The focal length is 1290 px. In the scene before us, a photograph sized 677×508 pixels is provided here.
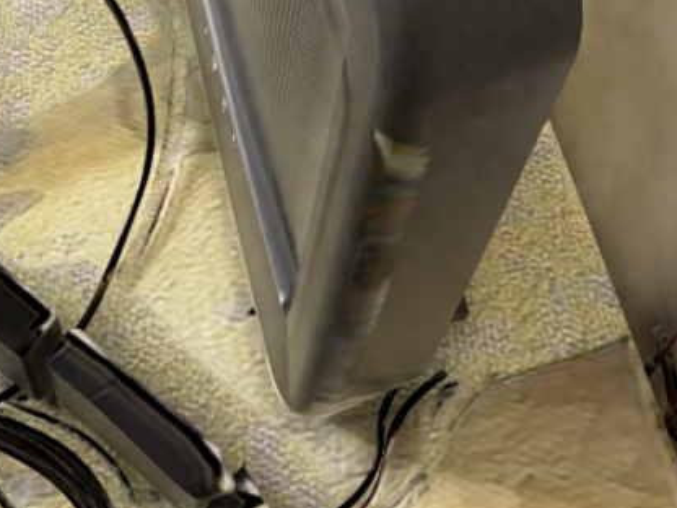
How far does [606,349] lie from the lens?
0.46 m

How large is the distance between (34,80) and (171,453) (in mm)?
176

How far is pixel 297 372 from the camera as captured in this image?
40.8 centimetres

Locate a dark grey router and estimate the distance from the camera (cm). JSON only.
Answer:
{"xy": [311, 30], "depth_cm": 33.3}

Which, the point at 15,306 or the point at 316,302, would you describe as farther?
the point at 15,306

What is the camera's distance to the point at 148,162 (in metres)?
0.47

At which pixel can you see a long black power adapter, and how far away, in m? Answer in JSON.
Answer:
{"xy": [173, 468], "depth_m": 0.398}

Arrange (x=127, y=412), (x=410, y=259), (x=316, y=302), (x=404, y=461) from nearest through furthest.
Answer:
(x=410, y=259), (x=316, y=302), (x=127, y=412), (x=404, y=461)

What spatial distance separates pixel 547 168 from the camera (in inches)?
19.28

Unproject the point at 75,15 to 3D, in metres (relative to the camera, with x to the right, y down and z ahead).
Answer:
(-0.106, -0.096, 0.512)

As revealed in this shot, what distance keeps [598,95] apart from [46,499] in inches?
9.38

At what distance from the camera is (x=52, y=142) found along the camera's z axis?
486 millimetres

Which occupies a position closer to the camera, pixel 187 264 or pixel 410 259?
pixel 410 259

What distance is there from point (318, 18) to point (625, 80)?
156mm

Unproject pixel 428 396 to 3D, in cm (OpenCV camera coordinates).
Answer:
(3.1, 4.8, 44.8)

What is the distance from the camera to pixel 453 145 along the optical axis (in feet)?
0.93

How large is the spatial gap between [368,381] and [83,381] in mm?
90

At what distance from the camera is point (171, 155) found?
48.5cm

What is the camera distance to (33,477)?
16.89 inches
